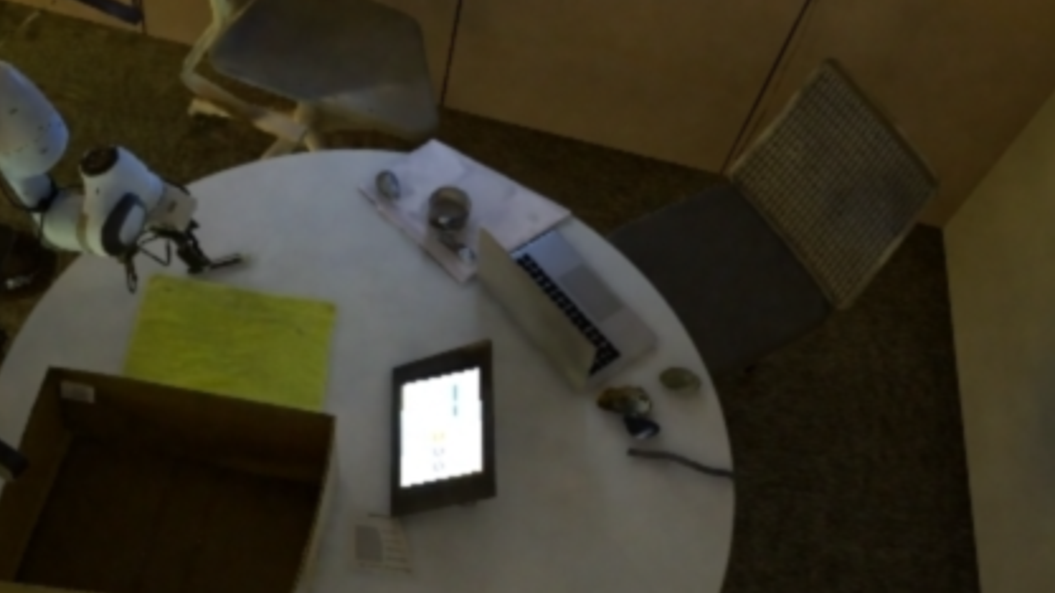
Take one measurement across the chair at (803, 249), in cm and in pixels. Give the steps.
True span ≈ 46.8 cm
Edges: (735, 165), (850, 306)
Apparent span = √((850 − 735)² + (306 − 165)²) = 182 px
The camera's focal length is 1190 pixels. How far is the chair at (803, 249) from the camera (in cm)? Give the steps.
Distance from the camera = focal length × true span ÷ apparent span = 1190 × 46.8 ÷ 182 = 306.0 cm
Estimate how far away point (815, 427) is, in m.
3.25
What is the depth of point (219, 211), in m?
2.40
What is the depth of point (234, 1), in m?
2.81
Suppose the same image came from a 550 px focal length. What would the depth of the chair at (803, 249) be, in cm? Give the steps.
Distance from the camera = focal length × true span ÷ apparent span = 550 × 46.8 ÷ 182 = 141.4 cm
